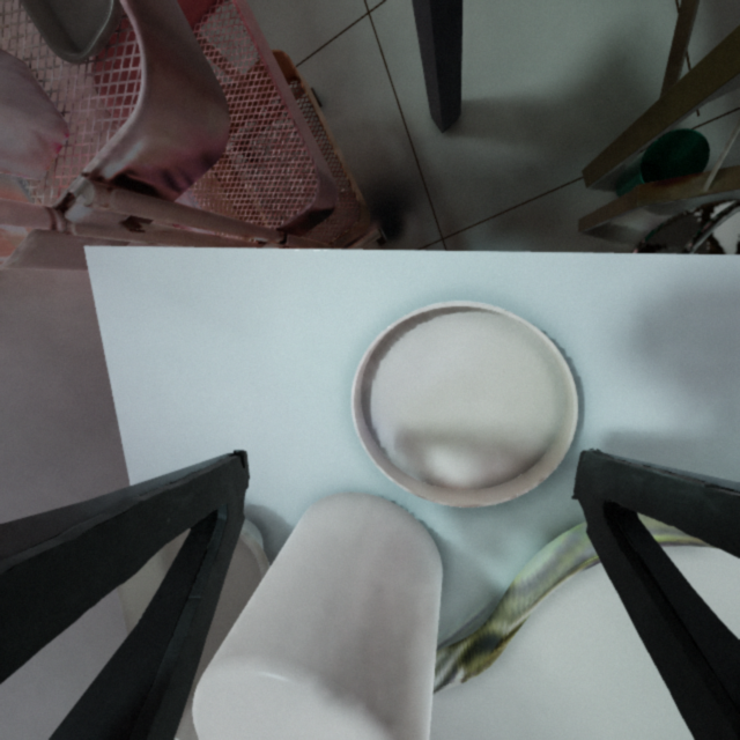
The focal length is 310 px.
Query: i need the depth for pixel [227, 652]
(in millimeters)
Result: 101 mm.
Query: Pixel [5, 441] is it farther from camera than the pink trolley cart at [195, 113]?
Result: Yes.
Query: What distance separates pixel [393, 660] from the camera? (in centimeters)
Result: 10.1 cm.
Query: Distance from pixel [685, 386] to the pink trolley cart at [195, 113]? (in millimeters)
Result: 380 mm.
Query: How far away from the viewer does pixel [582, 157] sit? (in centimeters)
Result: 78.0 cm.
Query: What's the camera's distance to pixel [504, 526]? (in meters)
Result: 0.149 m.
